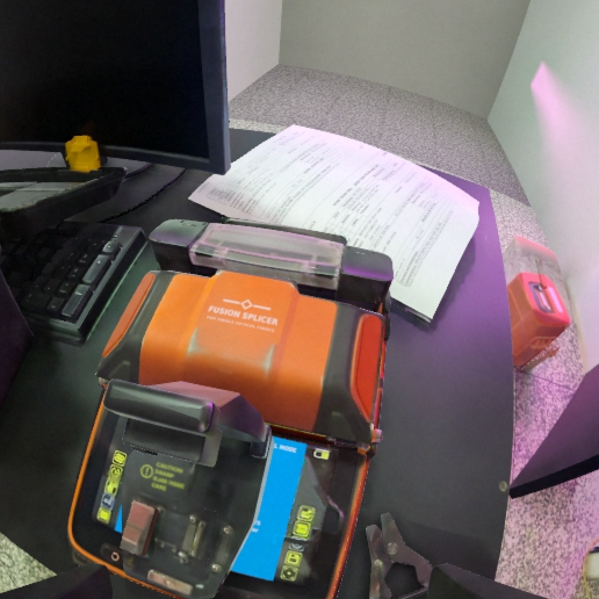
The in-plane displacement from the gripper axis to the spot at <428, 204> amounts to 16.6 cm to the right and 21.7 cm up.
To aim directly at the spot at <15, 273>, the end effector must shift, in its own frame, up.
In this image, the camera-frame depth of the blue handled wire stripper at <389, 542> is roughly 20.4 cm.
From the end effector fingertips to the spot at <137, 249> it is 34.5 cm.
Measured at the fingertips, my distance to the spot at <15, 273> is 38.3 cm.
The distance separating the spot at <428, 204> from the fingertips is 37.8 cm.
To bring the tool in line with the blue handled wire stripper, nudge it right.
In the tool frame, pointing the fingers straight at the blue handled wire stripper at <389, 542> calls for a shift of 7.7 cm to the right and 6.5 cm down.
